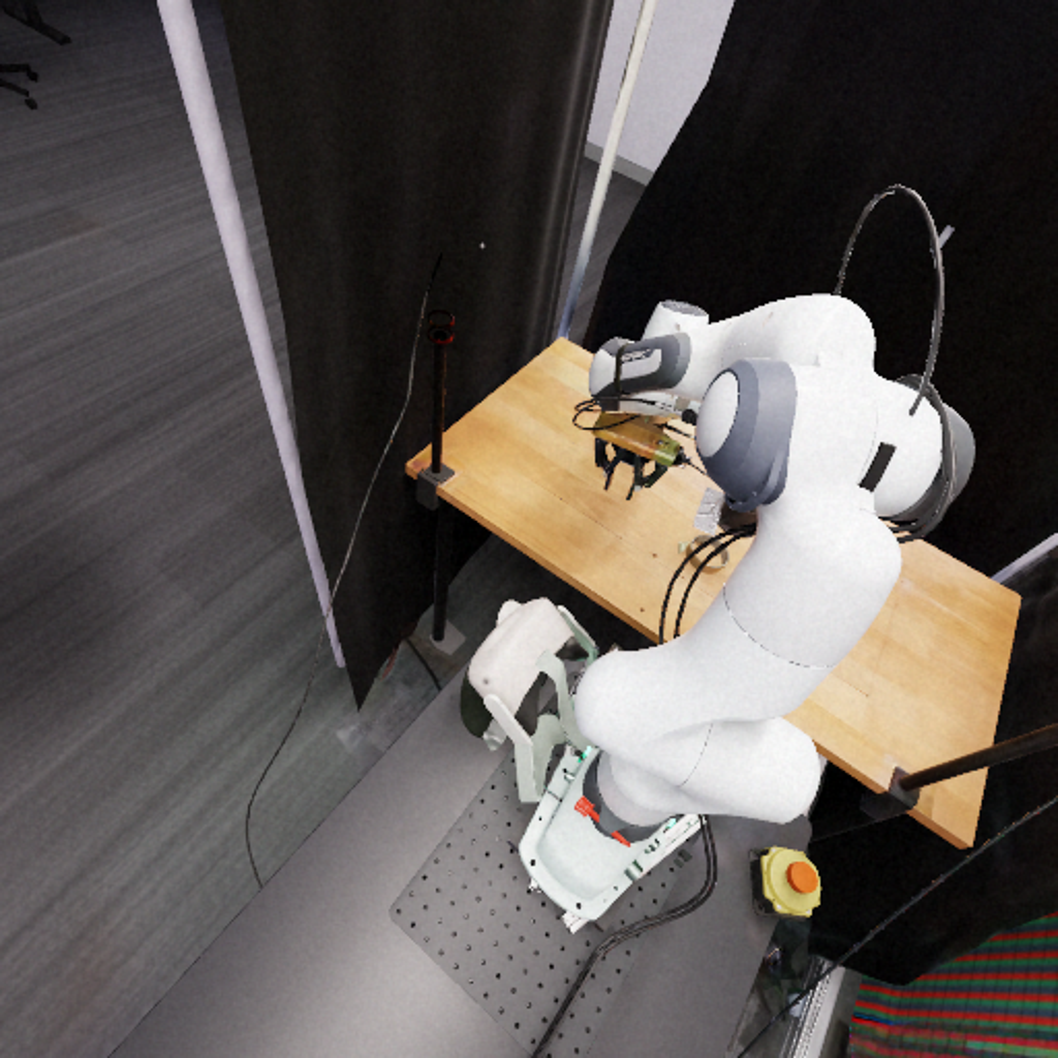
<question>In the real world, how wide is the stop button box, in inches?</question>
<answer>3.9 inches</answer>
